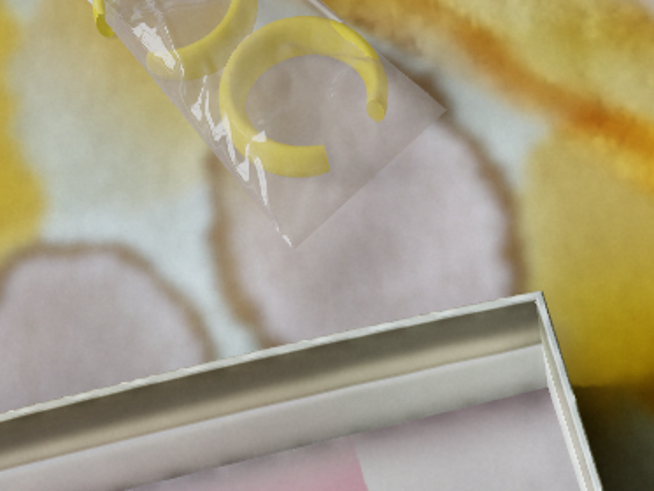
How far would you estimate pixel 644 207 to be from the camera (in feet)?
1.349

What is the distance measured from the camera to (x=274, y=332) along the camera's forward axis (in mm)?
406

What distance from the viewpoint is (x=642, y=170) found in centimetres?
41.5

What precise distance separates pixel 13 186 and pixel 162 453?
0.081 metres

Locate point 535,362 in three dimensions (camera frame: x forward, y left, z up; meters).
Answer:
(0.380, -0.041, -0.023)

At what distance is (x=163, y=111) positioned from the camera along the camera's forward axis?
0.432 m

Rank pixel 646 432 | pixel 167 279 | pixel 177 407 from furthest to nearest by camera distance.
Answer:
pixel 167 279, pixel 646 432, pixel 177 407

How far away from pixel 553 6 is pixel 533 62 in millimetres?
15

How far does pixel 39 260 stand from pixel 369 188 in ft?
0.240

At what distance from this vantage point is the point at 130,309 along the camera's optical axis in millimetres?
415

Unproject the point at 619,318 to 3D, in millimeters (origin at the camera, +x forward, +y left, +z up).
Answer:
(402, -61, -15)

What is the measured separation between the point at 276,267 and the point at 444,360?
0.181ft

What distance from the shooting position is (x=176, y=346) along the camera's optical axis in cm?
40.9

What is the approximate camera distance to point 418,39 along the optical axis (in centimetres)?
43.6

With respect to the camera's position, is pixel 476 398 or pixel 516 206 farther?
pixel 516 206

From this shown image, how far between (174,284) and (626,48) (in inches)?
4.46

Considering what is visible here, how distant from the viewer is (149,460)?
38.1 cm

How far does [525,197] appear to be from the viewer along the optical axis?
41.6 centimetres

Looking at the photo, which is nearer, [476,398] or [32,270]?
[476,398]

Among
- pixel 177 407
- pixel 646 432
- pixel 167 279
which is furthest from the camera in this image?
pixel 167 279

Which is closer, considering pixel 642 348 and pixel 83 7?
pixel 642 348

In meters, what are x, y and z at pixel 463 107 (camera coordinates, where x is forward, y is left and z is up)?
(0.427, -0.030, 0.031)

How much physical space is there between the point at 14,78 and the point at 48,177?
0.087ft
